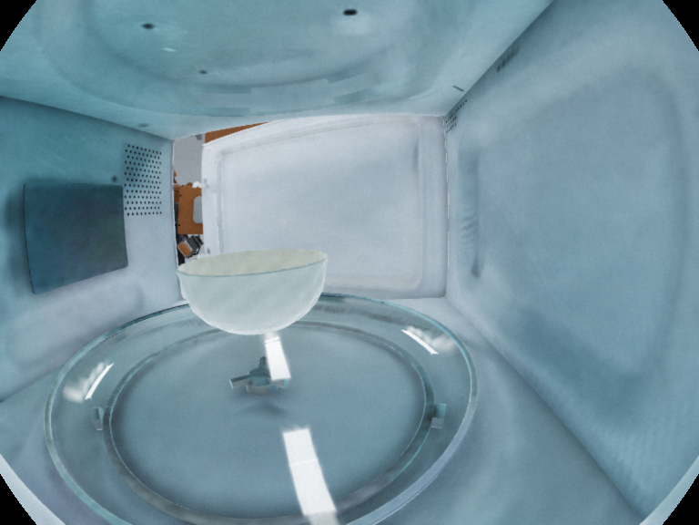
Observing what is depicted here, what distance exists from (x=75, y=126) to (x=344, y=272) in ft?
0.982

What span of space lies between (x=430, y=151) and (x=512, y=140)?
0.121m

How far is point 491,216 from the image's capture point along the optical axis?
181 millimetres

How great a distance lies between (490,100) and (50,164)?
0.940ft

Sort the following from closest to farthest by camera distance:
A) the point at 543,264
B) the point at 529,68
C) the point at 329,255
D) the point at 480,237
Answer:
the point at 529,68, the point at 543,264, the point at 480,237, the point at 329,255

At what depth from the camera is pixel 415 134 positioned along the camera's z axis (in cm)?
26.3

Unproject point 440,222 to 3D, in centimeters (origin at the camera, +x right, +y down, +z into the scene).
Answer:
(8.9, -3.8, 26.1)

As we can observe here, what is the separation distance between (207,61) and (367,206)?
0.686ft

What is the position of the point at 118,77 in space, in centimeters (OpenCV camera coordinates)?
(-15.1, -12.1, 11.1)

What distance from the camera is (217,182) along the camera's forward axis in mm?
363

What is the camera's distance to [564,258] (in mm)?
101

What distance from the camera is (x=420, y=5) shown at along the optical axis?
0.099m

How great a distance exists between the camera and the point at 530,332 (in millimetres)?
123

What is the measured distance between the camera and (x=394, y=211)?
0.286 metres

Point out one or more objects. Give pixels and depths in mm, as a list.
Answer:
- cream white bowl (282, 296): 144 mm

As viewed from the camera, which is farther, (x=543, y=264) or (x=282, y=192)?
(x=282, y=192)

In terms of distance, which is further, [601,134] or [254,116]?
[254,116]

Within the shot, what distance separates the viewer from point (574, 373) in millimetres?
82
